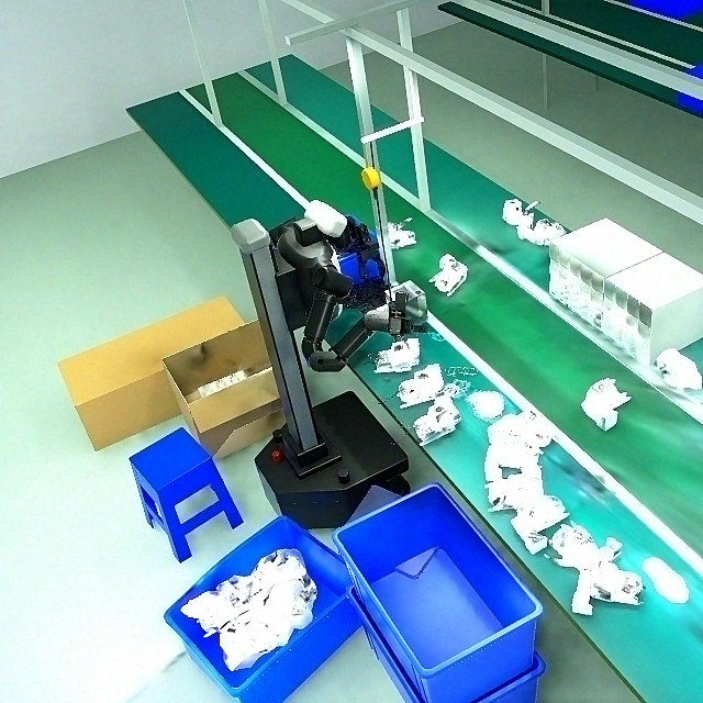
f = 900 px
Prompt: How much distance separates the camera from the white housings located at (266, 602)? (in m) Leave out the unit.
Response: 3.62

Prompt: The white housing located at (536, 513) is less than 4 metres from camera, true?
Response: yep

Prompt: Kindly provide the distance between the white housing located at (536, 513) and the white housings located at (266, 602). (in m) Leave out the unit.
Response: 1.26

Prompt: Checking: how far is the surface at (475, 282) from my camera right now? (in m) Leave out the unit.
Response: 4.19

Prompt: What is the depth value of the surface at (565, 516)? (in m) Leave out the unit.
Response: 3.02

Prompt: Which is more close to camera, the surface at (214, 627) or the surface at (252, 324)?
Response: surface at (214, 627)

